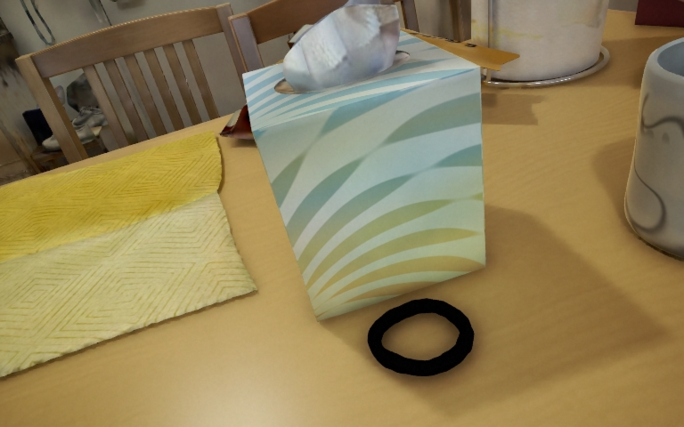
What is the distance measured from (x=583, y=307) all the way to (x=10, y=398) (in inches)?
13.52

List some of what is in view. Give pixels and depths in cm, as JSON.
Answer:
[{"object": "patterned tissue box", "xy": [385, 116], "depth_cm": 21.0}, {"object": "black ring", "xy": [407, 309], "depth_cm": 25.3}, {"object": "chair", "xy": [97, 51], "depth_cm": 98.7}, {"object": "yellow cloth", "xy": [70, 274], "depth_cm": 36.4}]

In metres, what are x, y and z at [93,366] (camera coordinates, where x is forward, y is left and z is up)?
(0.277, 0.157, -0.097)

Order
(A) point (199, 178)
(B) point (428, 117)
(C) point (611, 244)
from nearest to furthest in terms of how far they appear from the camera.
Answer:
(B) point (428, 117) → (C) point (611, 244) → (A) point (199, 178)

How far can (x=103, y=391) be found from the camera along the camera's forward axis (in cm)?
25.9

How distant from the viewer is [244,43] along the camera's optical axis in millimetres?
776

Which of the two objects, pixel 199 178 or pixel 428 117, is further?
pixel 199 178

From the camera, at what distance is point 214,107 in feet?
3.542

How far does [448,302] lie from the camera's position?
0.859 feet

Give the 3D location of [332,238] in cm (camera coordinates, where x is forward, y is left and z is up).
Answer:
(24.0, 0.5, -1.4)

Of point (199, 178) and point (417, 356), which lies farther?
point (199, 178)

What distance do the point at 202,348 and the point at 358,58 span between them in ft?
0.642

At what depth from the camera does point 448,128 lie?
0.222m

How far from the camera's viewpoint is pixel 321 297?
260mm

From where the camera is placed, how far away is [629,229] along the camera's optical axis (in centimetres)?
28.1

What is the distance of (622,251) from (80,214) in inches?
18.63

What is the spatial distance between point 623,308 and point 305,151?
187 mm

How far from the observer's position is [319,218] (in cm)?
23.1
